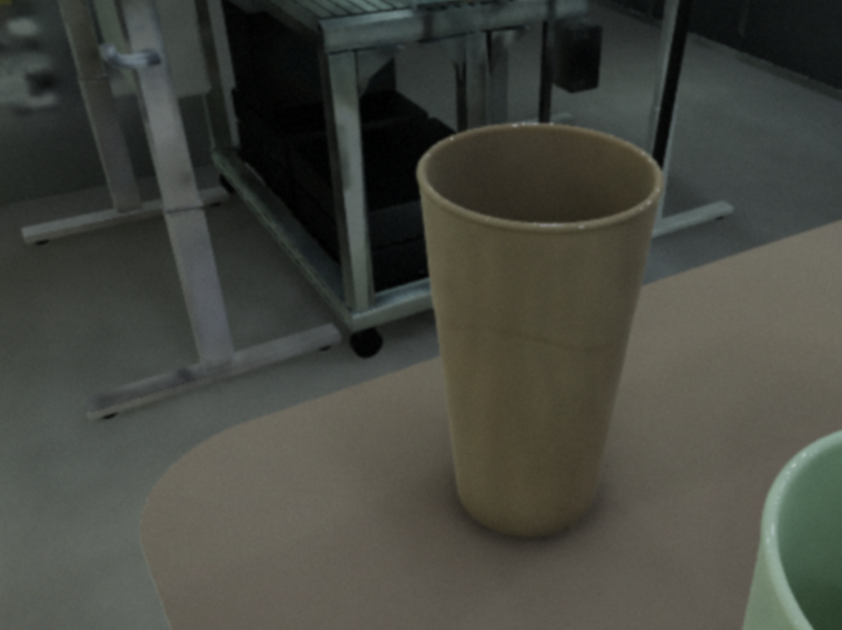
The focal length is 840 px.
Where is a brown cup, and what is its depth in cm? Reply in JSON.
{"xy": [531, 303], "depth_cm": 28.5}
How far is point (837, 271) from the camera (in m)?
0.569
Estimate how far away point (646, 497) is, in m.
0.392
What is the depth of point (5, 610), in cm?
139.2
